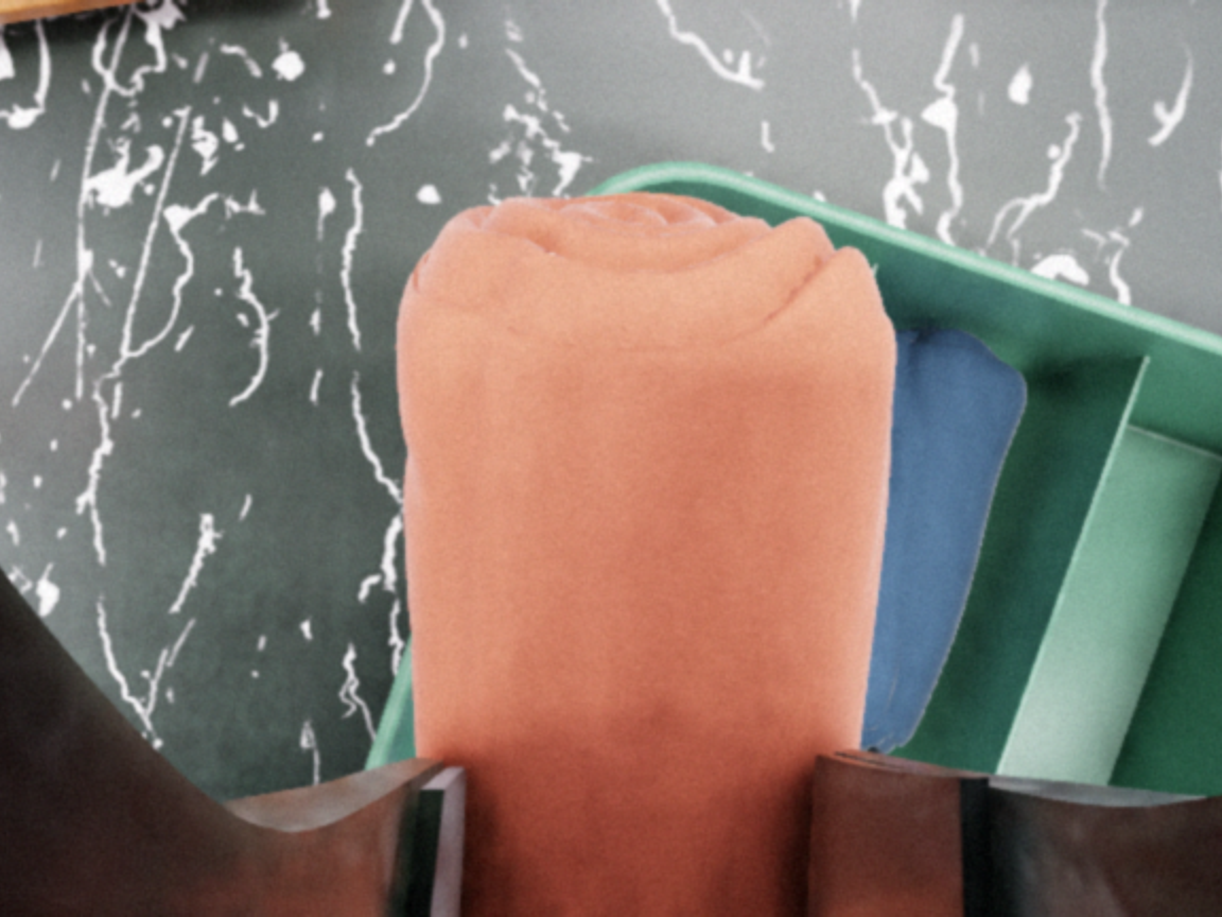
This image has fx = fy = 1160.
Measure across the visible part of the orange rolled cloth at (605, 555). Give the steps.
Real span ≈ 4.4 cm
Edges: (405, 555), (882, 555)
Span in the image = 882 - 405 = 477 px
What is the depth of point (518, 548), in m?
0.097
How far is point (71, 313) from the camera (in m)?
0.307
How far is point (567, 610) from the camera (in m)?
0.097
